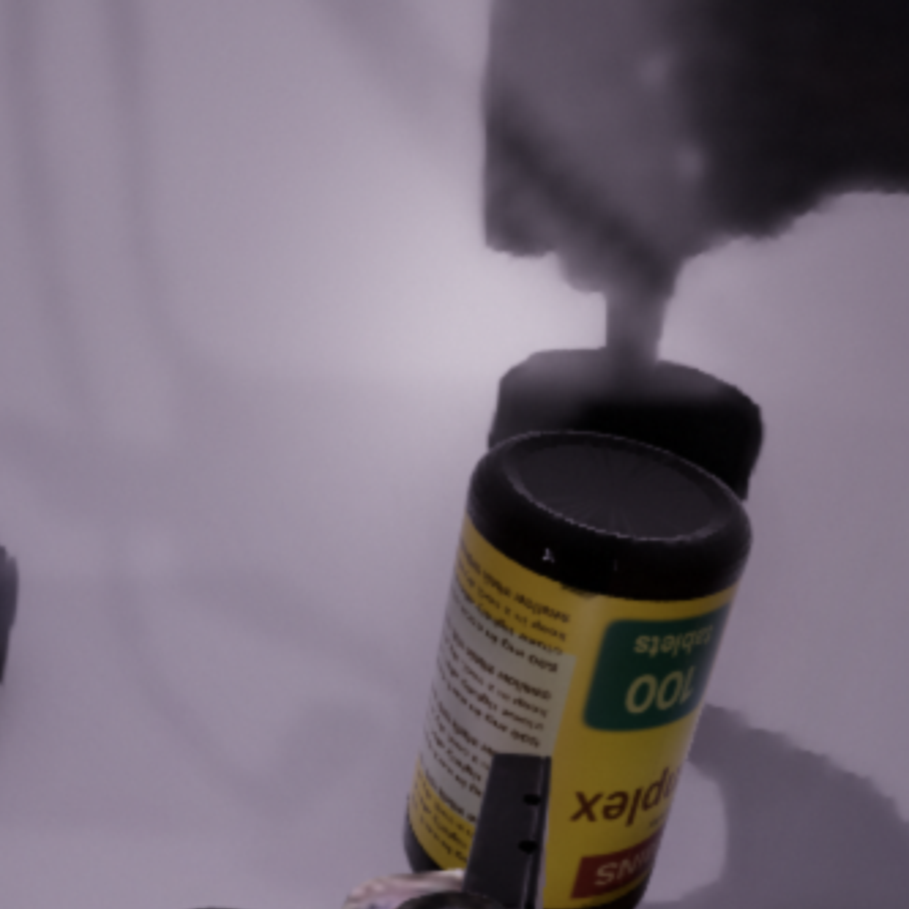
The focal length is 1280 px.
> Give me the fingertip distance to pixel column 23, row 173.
6.8 inches
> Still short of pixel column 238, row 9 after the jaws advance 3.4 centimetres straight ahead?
yes
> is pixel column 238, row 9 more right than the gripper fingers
no
